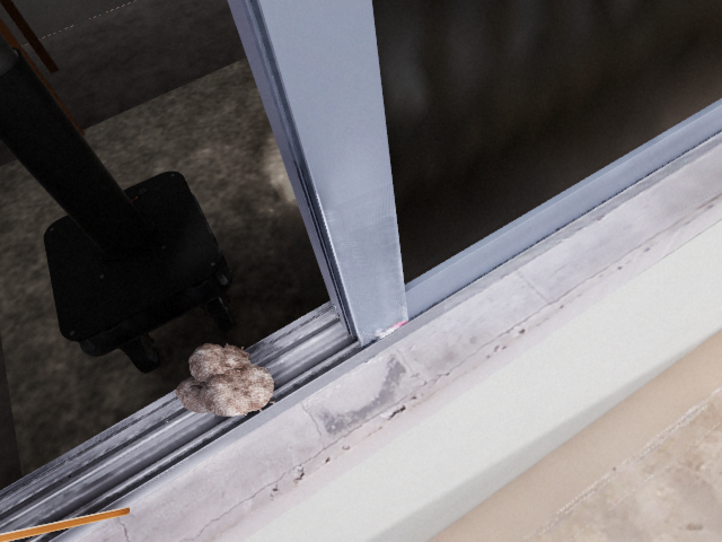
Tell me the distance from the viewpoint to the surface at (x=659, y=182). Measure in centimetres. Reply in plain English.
In camera coordinates, the surface at (x=659, y=182) has a depth of 59.7 centimetres.
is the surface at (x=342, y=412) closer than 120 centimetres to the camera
Yes.
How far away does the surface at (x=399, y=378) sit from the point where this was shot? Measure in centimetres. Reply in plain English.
The distance between the camera and the surface at (x=399, y=378) comes out to 50.7 centimetres.
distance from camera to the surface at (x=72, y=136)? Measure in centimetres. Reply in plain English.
Seen from the camera, the surface at (x=72, y=136) lies at a depth of 124.4 centimetres.
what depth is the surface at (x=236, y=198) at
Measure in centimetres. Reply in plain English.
In camera coordinates, the surface at (x=236, y=198) has a depth of 215.4 centimetres.
